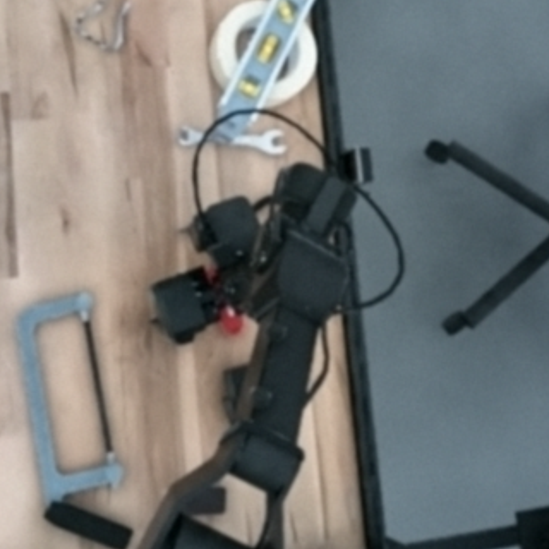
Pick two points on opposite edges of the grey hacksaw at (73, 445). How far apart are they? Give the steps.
Physical size ≈ 24.3 cm
Endpoints: (48, 301), (91, 541)
Size in the image = √((91 − 48)² + (541 − 301)²) = 244 px
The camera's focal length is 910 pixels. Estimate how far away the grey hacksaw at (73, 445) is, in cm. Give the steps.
Distance from the camera = focal length × physical size / size in the image = 910 × 24.3 / 244 = 90.6 cm
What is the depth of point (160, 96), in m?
1.02
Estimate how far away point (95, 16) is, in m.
1.01
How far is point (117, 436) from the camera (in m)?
0.95
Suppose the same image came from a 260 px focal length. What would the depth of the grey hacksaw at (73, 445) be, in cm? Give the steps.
Distance from the camera = focal length × physical size / size in the image = 260 × 24.3 / 244 = 25.9 cm
